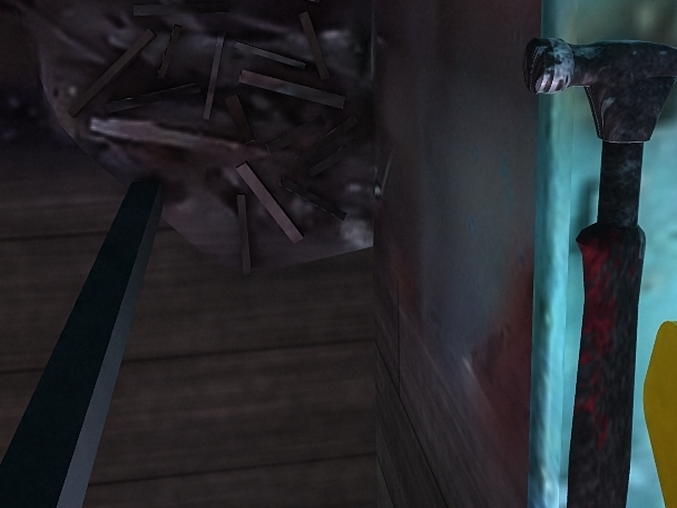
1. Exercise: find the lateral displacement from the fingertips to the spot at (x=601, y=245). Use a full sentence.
I need to move sideways to line up with the spot at (x=601, y=245), and the move is 143 millimetres right.
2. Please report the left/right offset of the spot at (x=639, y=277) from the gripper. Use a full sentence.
The off-center distance of the spot at (x=639, y=277) from the gripper centerline is 166 millimetres right.
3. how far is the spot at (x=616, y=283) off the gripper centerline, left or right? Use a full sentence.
The side-to-side move that centers the gripper on the spot at (x=616, y=283) is 152 millimetres right.
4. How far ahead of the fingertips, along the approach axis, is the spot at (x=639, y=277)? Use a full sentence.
Only counting the approach direction, the spot at (x=639, y=277) is forward of the fingertip plane by 269 millimetres.
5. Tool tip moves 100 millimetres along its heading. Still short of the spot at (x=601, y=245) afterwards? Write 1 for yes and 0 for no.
1
